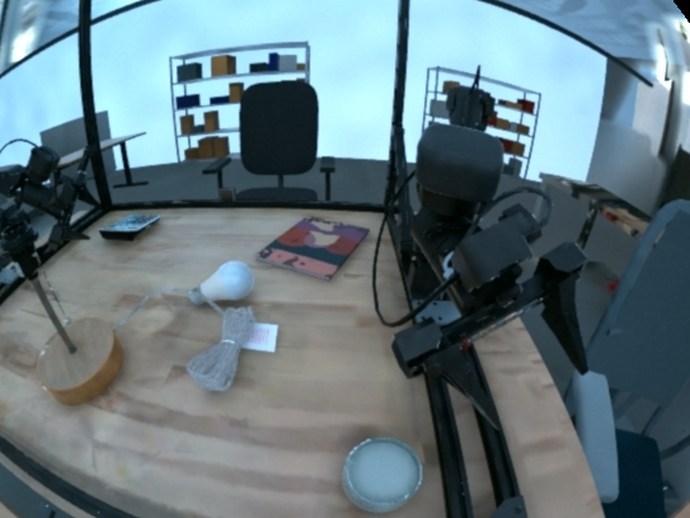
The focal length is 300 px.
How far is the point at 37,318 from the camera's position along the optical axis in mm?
341

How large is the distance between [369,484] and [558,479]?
0.223 metres

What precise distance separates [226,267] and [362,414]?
0.914 ft

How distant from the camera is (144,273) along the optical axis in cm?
48.9

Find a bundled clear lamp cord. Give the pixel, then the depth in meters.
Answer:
(228, 354), 0.309 meters

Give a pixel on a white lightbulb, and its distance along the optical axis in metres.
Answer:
[238, 273], 0.419 metres

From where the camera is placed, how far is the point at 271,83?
4.841 ft

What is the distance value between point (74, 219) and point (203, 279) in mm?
713

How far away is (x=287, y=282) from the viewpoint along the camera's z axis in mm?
497

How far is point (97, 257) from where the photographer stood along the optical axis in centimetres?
52.7

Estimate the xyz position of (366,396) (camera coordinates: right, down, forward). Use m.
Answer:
(0.026, 0.156, 0.318)

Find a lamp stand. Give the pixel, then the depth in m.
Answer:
(92, 340), 0.293 m

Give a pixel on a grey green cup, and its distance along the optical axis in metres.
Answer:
(371, 484), 0.201 metres

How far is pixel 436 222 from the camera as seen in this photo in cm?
27.0

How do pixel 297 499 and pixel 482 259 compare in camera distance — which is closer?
pixel 482 259

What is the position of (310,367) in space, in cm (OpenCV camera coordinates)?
(-4.1, 13.2, 35.0)

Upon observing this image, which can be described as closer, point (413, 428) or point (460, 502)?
point (460, 502)

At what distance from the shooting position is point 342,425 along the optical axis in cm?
28.4

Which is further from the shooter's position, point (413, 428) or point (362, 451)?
point (413, 428)

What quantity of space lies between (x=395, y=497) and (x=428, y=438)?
0.094 m

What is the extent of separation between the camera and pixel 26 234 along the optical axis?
7.29 inches
